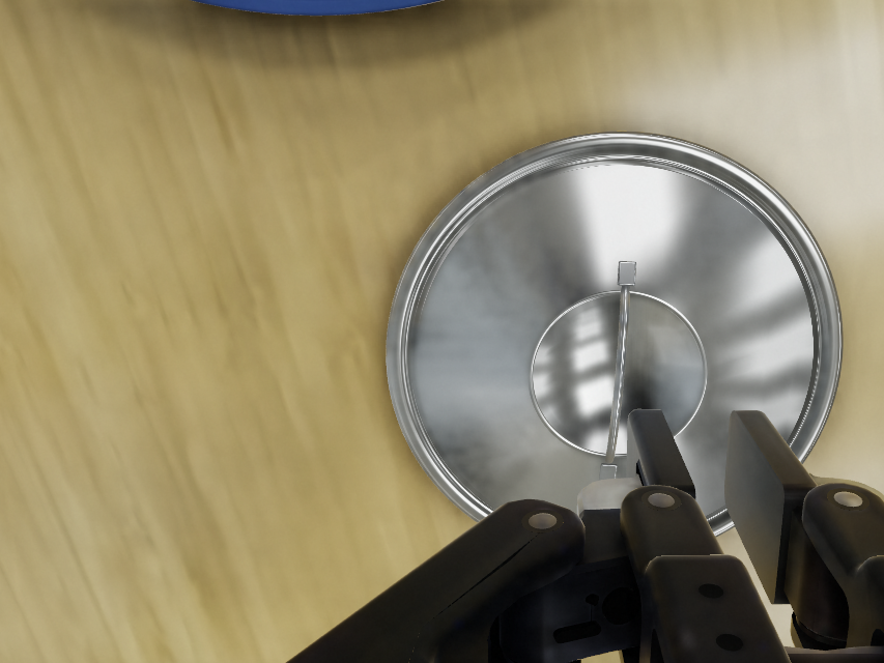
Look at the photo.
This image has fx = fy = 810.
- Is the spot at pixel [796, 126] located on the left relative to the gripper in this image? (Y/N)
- N
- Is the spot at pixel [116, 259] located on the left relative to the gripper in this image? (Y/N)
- Y
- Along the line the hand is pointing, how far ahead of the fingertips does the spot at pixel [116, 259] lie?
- 5.5 centimetres
